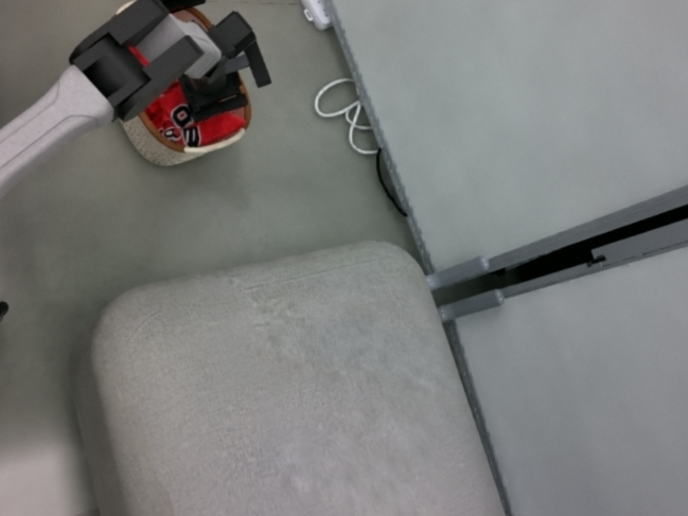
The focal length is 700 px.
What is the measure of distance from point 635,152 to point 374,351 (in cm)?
51.7

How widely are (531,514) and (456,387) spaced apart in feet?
1.58

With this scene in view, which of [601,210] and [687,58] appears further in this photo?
[601,210]

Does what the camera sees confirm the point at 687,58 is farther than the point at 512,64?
No

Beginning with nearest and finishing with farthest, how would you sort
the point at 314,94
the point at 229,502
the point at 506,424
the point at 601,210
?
the point at 229,502 → the point at 601,210 → the point at 506,424 → the point at 314,94

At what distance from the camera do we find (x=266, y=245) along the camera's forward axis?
1.47 meters

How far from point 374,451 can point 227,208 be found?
63.4cm

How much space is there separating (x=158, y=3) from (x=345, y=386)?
1.924ft

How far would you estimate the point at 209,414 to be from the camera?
0.93 metres

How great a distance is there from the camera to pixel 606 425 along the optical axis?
4.165 feet

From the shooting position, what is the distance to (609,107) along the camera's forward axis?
112.9 cm

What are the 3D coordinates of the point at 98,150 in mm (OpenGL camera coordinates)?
(-477, 208, -1336)

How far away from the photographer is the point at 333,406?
102.3cm

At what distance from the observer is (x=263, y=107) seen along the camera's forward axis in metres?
1.55

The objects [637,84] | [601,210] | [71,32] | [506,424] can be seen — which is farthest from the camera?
[506,424]

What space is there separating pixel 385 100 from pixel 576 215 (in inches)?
21.14

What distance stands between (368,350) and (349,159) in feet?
2.17

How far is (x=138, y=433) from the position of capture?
91.0 centimetres

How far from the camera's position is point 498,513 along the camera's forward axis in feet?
3.71

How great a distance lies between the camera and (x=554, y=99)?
120.7 centimetres

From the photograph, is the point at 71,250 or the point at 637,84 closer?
the point at 637,84

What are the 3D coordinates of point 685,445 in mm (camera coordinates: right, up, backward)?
(550, -302, -1148)

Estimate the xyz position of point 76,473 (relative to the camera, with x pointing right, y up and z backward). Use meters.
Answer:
(-0.454, -0.366, -1.177)
